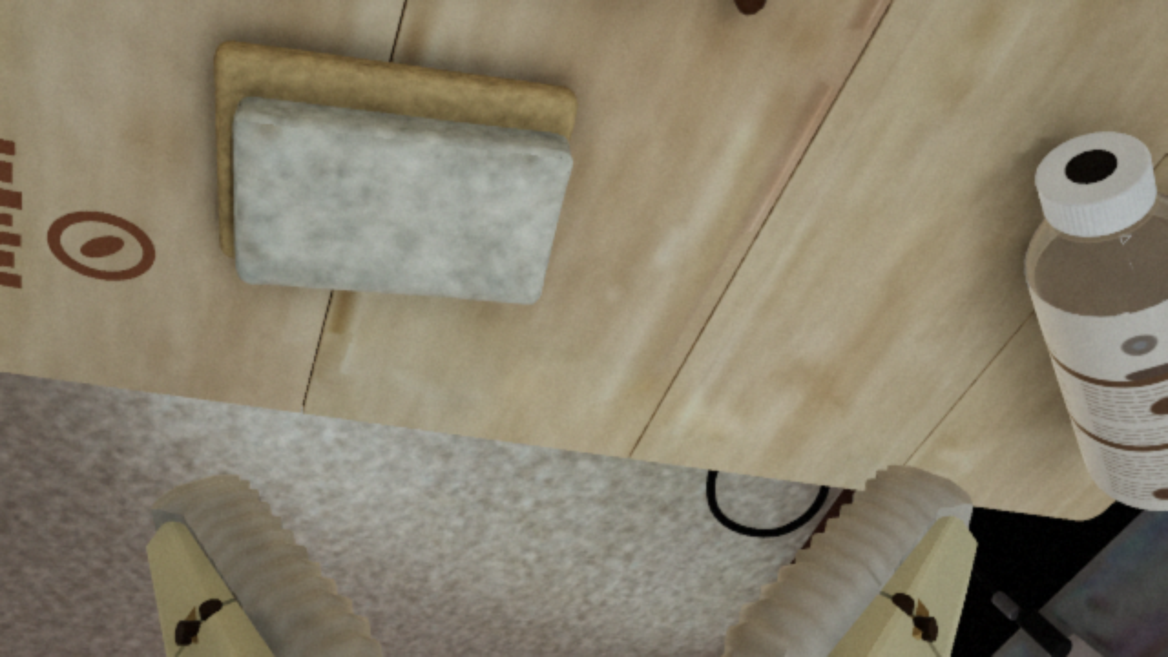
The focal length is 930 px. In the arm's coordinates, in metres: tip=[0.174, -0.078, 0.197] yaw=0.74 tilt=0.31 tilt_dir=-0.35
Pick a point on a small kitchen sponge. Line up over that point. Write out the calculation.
Small kitchen sponge: at (289, 143)
Spot straight below the gripper: (500, 100)
Gap right in the image ≈ -0.065 m
Gap up in the image ≈ -0.002 m
Image right, in the arm's axes = (cos(yaw), sin(yaw)) = (cos(0.74), sin(0.74)) = (0.738, 0.674)
Image up, in the arm's axes = (-sin(yaw), cos(yaw)) = (-0.674, 0.738)
Move = gap right * image right + gap up * image up = -0.065 * (0.738, 0.674) + (-0.002) * (-0.674, 0.738) = (-0.047, -0.045) m
Goal = tip + move = (0.174, -0.078) + (-0.047, -0.045) = (0.127, -0.123) m
Length of the move = sqrt((-0.047)^2 + (-0.045)^2) = 0.065 m
Lined up before moving (within 0.02 m)? 0.065 >= 0.02, so no
